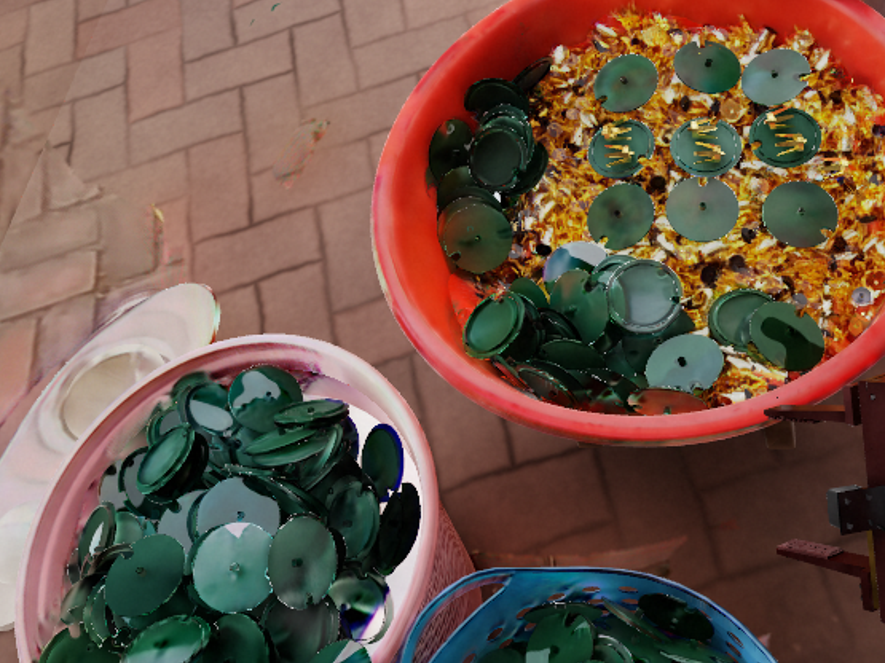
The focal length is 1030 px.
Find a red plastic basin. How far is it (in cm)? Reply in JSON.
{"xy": [394, 220], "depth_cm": 109.5}
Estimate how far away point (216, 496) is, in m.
0.97
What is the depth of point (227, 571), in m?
0.92
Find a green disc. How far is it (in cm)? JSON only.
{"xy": [807, 211], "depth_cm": 106.6}
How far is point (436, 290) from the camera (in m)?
1.12
